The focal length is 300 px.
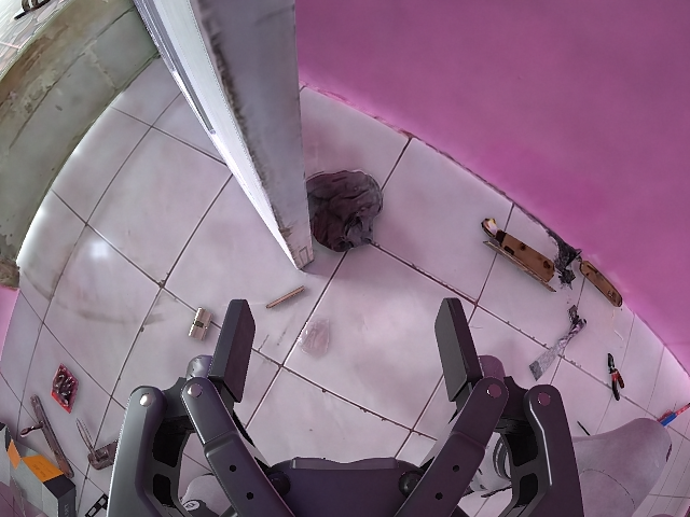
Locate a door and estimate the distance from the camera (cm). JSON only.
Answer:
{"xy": [249, 126], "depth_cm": 13.8}

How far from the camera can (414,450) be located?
543 mm

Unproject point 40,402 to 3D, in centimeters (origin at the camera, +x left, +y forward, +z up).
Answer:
(82.5, 45.8, -39.0)

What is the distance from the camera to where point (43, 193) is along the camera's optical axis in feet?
1.826

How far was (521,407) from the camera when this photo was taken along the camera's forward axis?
0.082m

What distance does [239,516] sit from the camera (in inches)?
2.12

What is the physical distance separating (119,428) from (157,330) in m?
0.279

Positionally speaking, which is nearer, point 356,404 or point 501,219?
point 356,404

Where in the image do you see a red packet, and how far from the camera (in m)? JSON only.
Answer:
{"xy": [59, 390], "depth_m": 0.472}

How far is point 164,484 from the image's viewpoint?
0.072 m

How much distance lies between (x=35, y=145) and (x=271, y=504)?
0.961m

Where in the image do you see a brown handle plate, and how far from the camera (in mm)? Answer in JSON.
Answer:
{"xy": [590, 271], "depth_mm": 627}

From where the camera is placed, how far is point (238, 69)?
0.100 m

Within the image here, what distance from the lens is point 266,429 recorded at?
0.530m

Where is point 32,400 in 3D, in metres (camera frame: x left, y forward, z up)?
(0.859, 0.450, -0.390)

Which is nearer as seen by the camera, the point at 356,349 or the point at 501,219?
the point at 356,349

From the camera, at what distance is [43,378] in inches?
18.83

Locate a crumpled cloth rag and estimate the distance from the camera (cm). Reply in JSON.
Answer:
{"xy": [345, 226], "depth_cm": 58.4}

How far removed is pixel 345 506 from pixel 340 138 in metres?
0.687

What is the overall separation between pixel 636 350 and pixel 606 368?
191 mm

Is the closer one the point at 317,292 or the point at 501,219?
the point at 317,292
